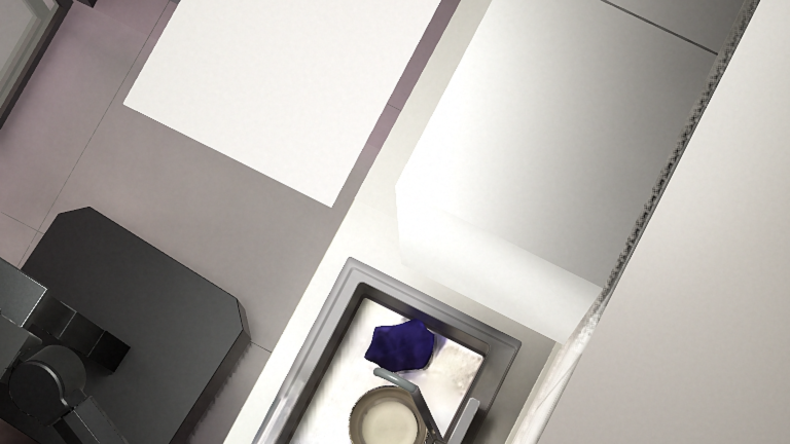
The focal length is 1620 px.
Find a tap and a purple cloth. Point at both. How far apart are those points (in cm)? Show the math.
Tap: at (469, 413), depth ≈ 364.2 cm
Purple cloth: at (381, 352), depth ≈ 395.7 cm
Difference across the image ≈ 23.2 cm
Depth difference = 395.7 - 364.2 = 31.5 cm
Total distance = √(difference across the image² + depth difference²) = √(23.2² + 31.5²) = 39.1 cm
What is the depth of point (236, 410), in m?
4.559
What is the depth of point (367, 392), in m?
3.881
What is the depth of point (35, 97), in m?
4.751
